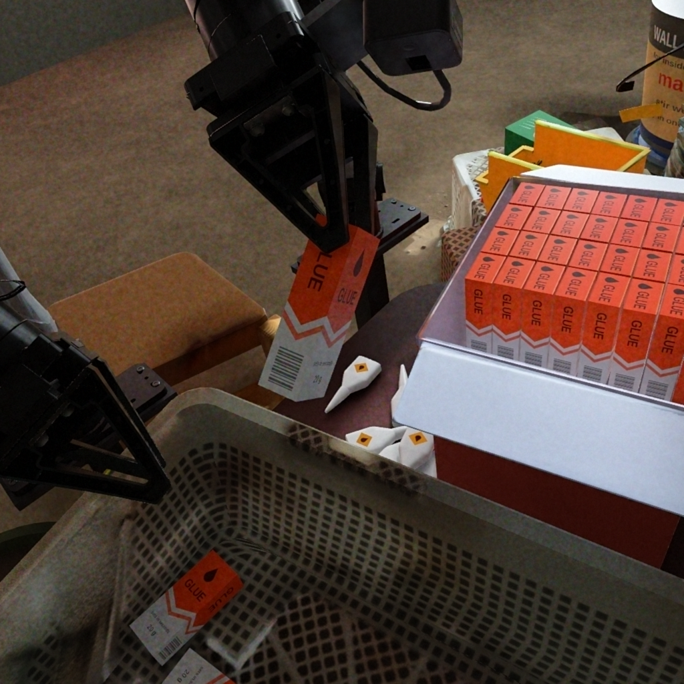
Q1. Estimate the camera's range to the orange glue box located at (166,620). Tell me briefly.
A1. 55.0 cm from the camera.

Q2. Estimate the camera's range to the packed orange box located at (474,300). Tell me briefly.
A2. 53.9 cm from the camera.

Q3. Estimate the camera's range to point (194,562). Tell me briefly.
A3. 61.0 cm from the camera.

Q4. Estimate the camera's range to point (37,595). Tell me briefly.
A4. 45.9 cm from the camera.

Q5. Estimate the camera's range to point (245,320). Tell me briefly.
A5. 101.4 cm from the camera.

Q6. Estimate the camera's range to point (392,682). Tell me briefly.
A6. 50.8 cm from the camera.

